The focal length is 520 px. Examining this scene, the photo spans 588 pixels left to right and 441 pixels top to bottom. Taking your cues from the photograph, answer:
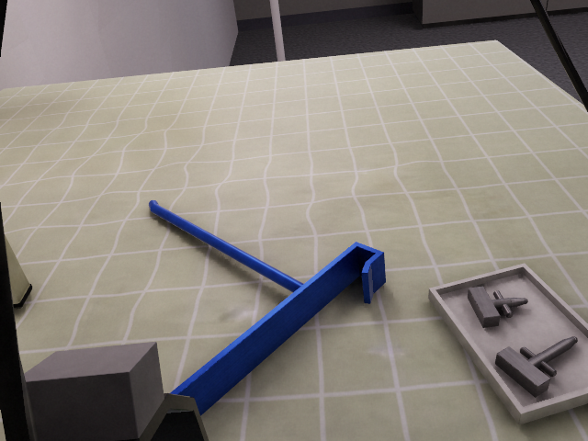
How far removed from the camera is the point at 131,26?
1454mm

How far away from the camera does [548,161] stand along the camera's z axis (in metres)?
0.438

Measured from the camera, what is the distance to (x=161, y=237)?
1.333 ft

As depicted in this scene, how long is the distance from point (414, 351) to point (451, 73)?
0.453 metres

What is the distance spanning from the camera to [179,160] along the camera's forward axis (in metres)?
0.520

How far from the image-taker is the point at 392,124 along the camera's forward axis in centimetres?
53.3

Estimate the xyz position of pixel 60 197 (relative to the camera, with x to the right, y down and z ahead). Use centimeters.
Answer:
(-21.7, -2.2, 48.3)

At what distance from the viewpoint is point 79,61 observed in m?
1.085

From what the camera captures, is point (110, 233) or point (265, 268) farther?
point (110, 233)

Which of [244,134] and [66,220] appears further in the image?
[244,134]

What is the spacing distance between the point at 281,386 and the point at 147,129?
0.409m

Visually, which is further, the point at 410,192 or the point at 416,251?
the point at 410,192

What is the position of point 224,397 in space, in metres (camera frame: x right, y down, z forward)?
(-0.036, 0.093, 0.273)

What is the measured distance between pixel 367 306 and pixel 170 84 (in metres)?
0.520

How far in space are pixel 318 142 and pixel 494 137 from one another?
0.545 ft

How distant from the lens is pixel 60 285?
370 millimetres

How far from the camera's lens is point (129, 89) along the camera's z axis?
727 mm
